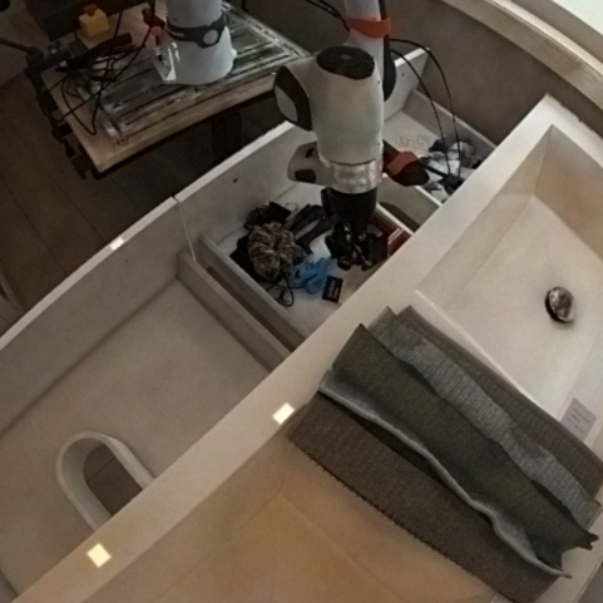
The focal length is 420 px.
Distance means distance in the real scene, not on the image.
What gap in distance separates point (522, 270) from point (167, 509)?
0.683 metres

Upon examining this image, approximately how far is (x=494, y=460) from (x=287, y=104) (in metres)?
0.488

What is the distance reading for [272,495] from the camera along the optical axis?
50.2 cm

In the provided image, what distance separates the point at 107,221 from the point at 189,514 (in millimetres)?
1432

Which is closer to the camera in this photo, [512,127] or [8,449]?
[8,449]

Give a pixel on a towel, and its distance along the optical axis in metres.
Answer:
(418, 384), 0.383 metres

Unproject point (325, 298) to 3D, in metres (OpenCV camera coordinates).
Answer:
(0.044, -0.005, 0.770)

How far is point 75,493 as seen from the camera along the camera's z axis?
1.761ft

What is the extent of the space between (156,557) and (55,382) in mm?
429

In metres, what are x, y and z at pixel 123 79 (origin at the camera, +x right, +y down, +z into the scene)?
(-0.407, -0.520, 0.812)

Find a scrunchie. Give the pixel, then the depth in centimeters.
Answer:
(266, 240), 73.9 centimeters

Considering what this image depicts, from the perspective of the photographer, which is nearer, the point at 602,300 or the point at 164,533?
the point at 164,533

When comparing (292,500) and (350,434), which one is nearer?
(350,434)

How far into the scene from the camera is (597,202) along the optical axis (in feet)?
2.291

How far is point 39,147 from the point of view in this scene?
1.666 meters

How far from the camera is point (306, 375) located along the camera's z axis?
44.9 centimetres

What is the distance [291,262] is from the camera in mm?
755

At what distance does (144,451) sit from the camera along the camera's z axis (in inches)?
24.83

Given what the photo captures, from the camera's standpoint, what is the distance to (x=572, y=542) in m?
0.351
